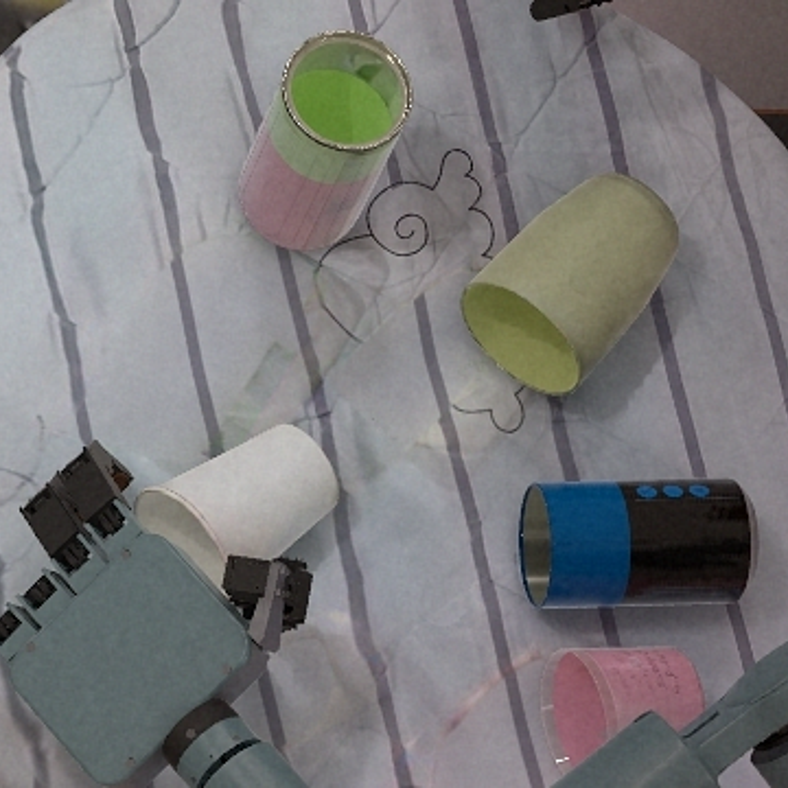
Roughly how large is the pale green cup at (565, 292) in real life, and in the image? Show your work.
Physical span: about 12.7 cm
Edges: (495, 363), (660, 198)
Span in pixels = sqrt((660 - 495)^2 + (363 - 198)^2) = 233 px
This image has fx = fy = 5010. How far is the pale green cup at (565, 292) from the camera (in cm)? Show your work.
Distance from the camera = focal length * physical span / span in pixels = 5010 * 12.7 / 233 = 273.1 cm
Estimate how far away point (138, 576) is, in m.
2.503
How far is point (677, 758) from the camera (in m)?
2.436
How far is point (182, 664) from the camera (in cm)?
248.3
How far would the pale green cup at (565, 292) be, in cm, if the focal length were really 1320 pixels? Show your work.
Distance from the camera = focal length * physical span / span in pixels = 1320 * 12.7 / 233 = 71.9 cm
